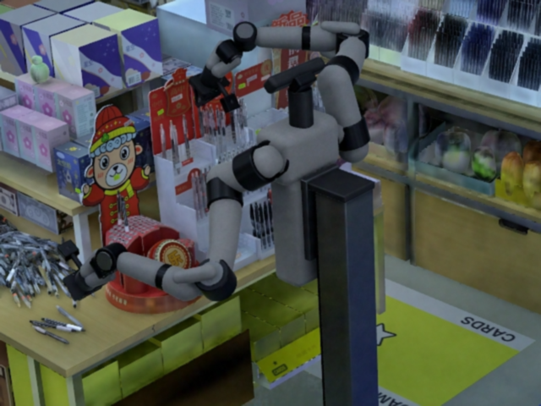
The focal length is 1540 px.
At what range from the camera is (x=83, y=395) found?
155.96 inches

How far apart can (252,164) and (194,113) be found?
74.3 cm

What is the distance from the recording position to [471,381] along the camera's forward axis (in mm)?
5100

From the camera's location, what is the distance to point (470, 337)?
5.34 metres

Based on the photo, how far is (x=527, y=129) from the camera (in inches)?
203.94

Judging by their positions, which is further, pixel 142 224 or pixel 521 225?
pixel 521 225

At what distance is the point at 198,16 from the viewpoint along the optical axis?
4655 millimetres

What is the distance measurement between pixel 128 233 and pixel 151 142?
28.7cm

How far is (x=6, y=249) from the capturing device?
14.523ft

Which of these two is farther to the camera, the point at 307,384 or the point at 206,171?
the point at 307,384

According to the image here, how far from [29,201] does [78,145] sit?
48.9cm

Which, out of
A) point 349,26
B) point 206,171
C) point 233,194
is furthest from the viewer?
point 206,171

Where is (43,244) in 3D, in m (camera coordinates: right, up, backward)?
(-0.648, -0.117, -4.408)

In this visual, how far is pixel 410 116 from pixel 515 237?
578 mm

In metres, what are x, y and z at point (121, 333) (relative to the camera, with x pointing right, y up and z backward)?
(-0.388, -0.340, -4.014)

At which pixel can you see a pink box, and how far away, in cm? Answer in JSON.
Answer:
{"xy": [54, 131], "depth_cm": 416.2}

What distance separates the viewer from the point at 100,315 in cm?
410.6

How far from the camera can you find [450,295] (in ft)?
18.40
